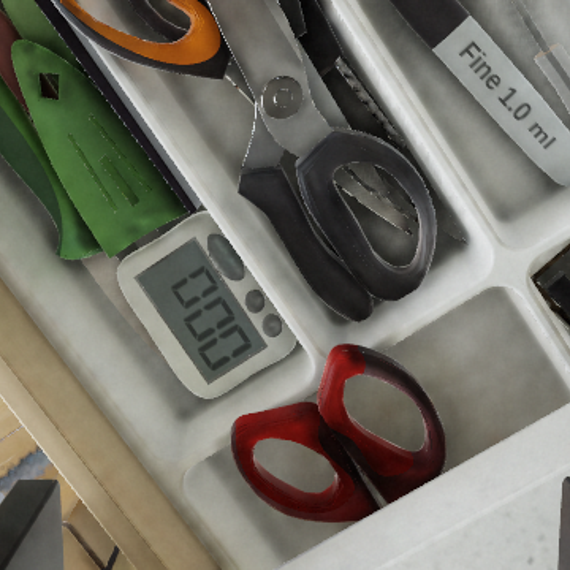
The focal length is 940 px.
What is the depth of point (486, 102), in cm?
41.5
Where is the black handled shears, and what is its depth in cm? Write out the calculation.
Position in the image: (322, 152)
Opposite edges: (234, 57), (411, 292)
Size in the image = √((411 - 234)² + (292 - 57)²) = 294 px
Physical size ≈ 13.6 cm
Distance = focal length · physical size / size in the image = 940 · 13.6 / 294 = 43.5 cm
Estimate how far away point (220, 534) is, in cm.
45.7
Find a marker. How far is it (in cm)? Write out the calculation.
Position in the image: (463, 34)
Opposite edges: (475, 98), (512, 64)
Size in the image = √((512 - 475)² + (98 - 64)²) = 50 px
Physical size ≈ 2.1 cm
Distance = focal length · physical size / size in the image = 940 · 2.1 / 50 = 39.5 cm
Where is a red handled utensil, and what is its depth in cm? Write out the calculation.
Position in the image: (347, 445)
Opposite edges: (264, 501), (422, 384)
Size in the image = √((422 - 264)² + (501 - 384)²) = 197 px
Physical size ≈ 9.2 cm
Distance = focal length · physical size / size in the image = 940 · 9.2 / 197 = 43.9 cm
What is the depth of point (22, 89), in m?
0.430
